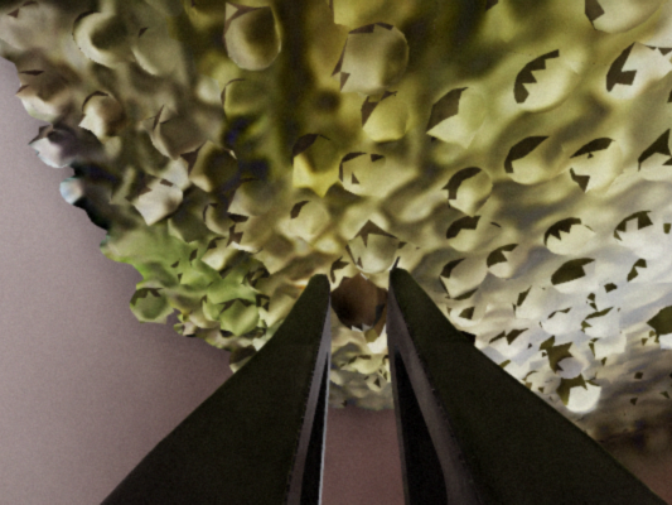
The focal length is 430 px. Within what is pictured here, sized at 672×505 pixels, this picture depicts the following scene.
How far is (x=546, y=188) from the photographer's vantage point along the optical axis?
0.384 ft

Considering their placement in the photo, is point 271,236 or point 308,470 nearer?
point 308,470

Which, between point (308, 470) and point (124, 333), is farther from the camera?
point (124, 333)

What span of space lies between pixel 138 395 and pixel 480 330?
15.4 centimetres

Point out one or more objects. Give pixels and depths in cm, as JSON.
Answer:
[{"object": "brown seed pod", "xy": [357, 296], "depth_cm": 9.6}]

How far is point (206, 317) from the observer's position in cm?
17.6

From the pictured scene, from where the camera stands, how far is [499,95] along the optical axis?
0.104 meters

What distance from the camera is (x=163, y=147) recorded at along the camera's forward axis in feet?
0.405

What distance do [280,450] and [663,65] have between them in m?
0.113

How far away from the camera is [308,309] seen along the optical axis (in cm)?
8.3

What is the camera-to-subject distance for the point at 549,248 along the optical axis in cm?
12.6

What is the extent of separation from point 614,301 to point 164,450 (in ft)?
0.498

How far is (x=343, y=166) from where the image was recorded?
0.116 metres

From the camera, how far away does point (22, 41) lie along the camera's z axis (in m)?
0.118

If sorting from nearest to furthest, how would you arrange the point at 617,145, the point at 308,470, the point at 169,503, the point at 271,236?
1. the point at 169,503
2. the point at 308,470
3. the point at 617,145
4. the point at 271,236

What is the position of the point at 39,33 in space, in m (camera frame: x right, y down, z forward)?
(-0.080, -0.059, 0.118)

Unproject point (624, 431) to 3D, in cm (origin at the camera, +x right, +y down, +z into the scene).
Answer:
(15.9, 9.8, 23.0)

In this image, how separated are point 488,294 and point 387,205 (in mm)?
51
